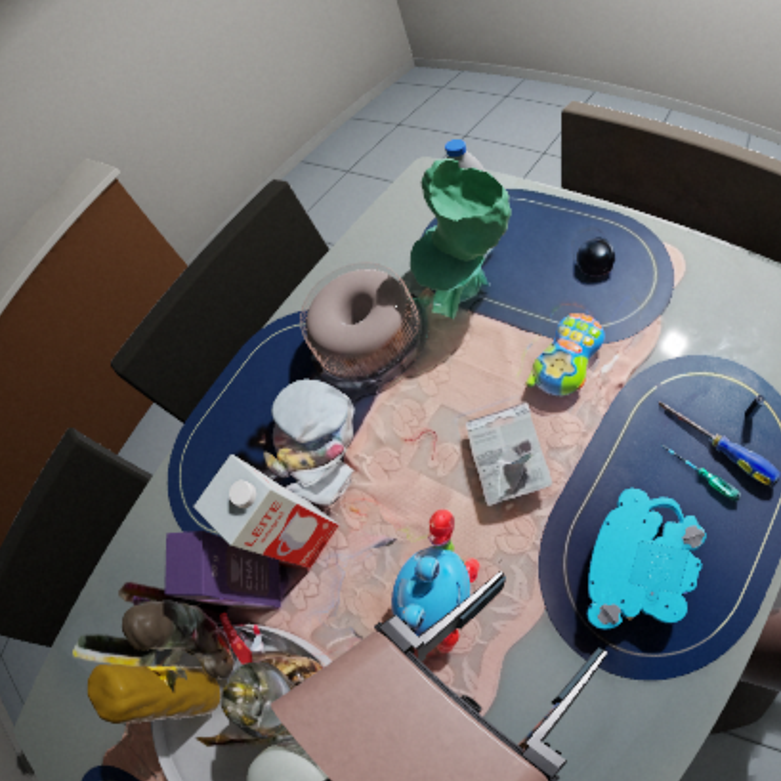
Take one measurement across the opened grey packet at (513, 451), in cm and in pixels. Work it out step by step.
Actual size ≈ 8.6 cm
Edges: (475, 464), (540, 443)
Size in pixels = √((540 − 475)² + (464 − 443)²) = 68 px
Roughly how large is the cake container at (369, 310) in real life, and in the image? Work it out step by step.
Actual size ≈ 16.4 cm
Edges: (309, 345), (410, 295)
Size in pixels = √((410 − 309)² + (345 − 295)²) = 113 px
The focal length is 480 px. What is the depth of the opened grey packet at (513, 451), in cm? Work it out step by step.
Distance = focal length × actual size ÷ size in pixels = 480 × 8.6 ÷ 68 = 60.7 cm
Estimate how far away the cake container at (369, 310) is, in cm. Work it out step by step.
Distance = focal length × actual size ÷ size in pixels = 480 × 16.4 ÷ 113 = 69.7 cm
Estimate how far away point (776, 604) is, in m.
1.002
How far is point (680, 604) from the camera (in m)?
0.444
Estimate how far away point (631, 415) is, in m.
0.616
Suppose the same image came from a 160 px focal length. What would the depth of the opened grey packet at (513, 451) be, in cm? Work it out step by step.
Distance = focal length × actual size ÷ size in pixels = 160 × 8.6 ÷ 68 = 20.2 cm
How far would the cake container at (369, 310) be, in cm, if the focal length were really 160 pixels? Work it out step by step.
Distance = focal length × actual size ÷ size in pixels = 160 × 16.4 ÷ 113 = 23.2 cm
